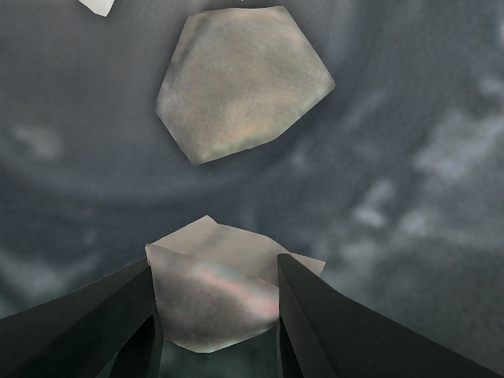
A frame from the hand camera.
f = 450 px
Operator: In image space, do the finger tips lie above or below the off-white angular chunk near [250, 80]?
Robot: Below.
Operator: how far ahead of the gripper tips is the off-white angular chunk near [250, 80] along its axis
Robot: 4.1 cm.
